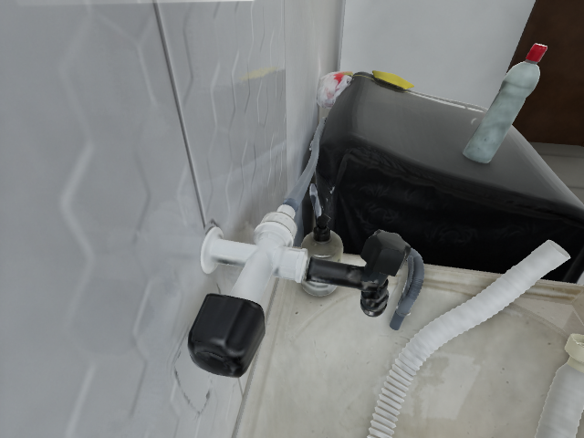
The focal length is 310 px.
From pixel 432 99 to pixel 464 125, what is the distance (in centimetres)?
20.2

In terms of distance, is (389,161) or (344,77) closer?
(389,161)

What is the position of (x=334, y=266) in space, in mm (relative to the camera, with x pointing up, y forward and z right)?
(-33, 214, 29)

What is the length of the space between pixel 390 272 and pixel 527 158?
0.817m

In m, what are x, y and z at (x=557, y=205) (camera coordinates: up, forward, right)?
(0.026, 0.619, 0.528)

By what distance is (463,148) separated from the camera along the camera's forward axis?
2.500 feet

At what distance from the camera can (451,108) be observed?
99.3 centimetres

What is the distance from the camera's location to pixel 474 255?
70.9 cm

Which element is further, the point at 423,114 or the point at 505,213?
the point at 423,114

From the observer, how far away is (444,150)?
73.3 cm

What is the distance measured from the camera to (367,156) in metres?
0.612

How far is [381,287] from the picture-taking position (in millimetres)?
208

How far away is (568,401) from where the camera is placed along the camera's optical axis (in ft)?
1.451

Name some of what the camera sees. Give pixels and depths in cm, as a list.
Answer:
- white plastic bag [337, 84]: 99.5 cm
- dark grey drain hose [417, 263]: 55.9 cm
- black faucet knob [379, 257]: 18.7 cm
- white tee valve [234, 339]: 16.1 cm
- pale blue bottle [496, 125]: 66.0 cm
- white flexible drain hose [401, 376]: 53.9 cm

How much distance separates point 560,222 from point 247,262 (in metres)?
0.688

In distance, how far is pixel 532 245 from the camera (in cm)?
66.1

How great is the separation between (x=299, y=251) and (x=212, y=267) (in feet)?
0.232

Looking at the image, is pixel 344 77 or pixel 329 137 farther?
pixel 344 77
